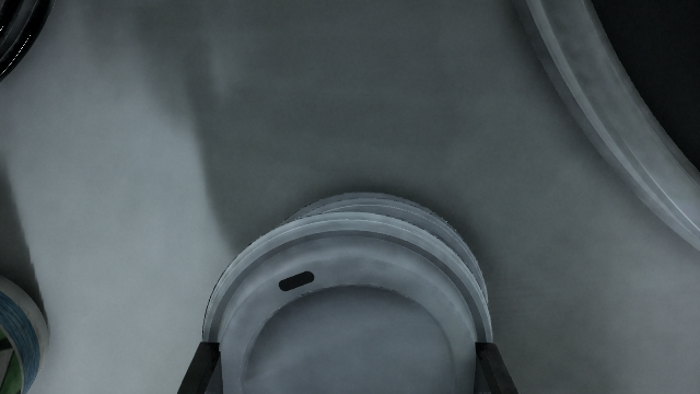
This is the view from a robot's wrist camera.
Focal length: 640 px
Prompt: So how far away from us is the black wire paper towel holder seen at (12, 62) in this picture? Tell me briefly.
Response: Close to 220 mm.

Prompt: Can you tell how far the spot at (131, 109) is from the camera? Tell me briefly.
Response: Roughly 229 mm from the viewpoint.

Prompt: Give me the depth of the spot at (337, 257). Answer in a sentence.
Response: Its depth is about 176 mm.

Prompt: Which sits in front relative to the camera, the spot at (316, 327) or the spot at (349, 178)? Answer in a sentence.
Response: That's the spot at (316, 327).

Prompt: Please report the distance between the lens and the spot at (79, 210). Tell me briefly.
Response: 241 mm or so.

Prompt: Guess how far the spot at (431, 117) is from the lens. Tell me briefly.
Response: Looks like 228 mm.

